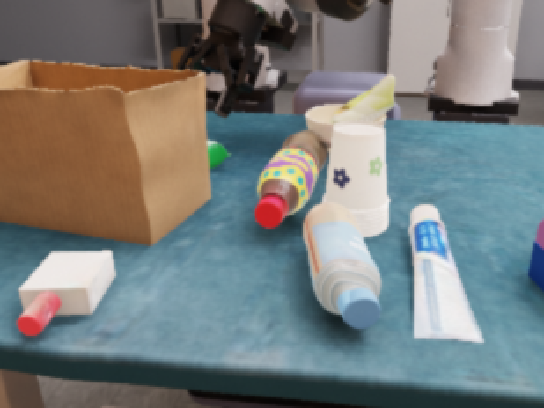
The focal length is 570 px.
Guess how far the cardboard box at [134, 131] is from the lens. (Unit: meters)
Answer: Depth: 0.574 meters.
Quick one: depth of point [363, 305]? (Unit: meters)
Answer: The camera is 0.446 meters from point [363, 305].
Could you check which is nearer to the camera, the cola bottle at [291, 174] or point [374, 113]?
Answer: The cola bottle at [291, 174], I think.
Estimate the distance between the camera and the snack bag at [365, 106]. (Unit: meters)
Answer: The snack bag at [365, 106] sits about 0.812 meters away.
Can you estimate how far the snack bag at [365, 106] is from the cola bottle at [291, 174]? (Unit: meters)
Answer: It's about 0.233 meters.
